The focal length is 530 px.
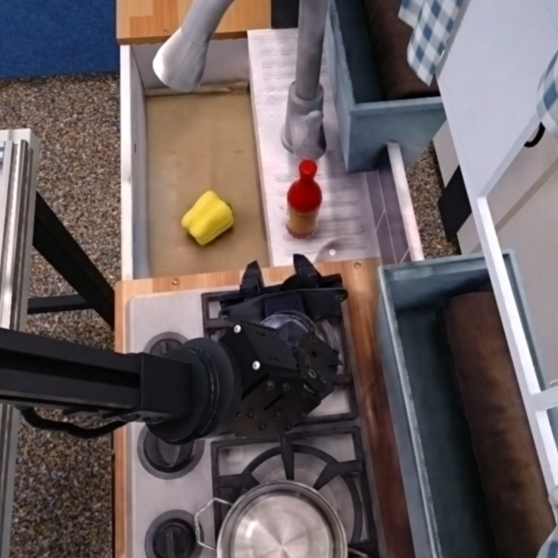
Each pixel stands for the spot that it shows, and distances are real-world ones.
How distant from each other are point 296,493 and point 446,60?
0.345m

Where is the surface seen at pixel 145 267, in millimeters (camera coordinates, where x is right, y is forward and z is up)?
(-156, 628, 13)

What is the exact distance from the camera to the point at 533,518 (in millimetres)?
325

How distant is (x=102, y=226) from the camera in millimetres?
1159

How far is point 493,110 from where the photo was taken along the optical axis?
286mm

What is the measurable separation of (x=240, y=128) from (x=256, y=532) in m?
0.520

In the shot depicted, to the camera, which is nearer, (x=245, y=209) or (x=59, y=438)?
(x=245, y=209)

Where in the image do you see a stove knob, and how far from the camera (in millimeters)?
(175, 536), 434 millimeters

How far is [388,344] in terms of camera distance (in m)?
0.401

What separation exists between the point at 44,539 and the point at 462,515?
2.700ft

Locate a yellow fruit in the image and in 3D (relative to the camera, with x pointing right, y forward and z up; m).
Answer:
(212, 208), at (-0.079, 0.632, 0.083)

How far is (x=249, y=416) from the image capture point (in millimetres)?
265

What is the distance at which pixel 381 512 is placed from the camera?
18.38 inches

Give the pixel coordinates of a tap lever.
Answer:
(314,149)

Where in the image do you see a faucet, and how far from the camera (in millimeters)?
[180, 50], 428 millimeters

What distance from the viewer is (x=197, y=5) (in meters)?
0.406

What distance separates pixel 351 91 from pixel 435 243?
30.34 inches

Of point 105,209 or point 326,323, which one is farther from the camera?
point 105,209

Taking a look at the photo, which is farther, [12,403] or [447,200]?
[447,200]

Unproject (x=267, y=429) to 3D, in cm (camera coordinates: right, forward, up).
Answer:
(-0.6, 29.5, -8.3)

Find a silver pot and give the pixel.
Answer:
(293, 522)

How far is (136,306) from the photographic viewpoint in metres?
0.522
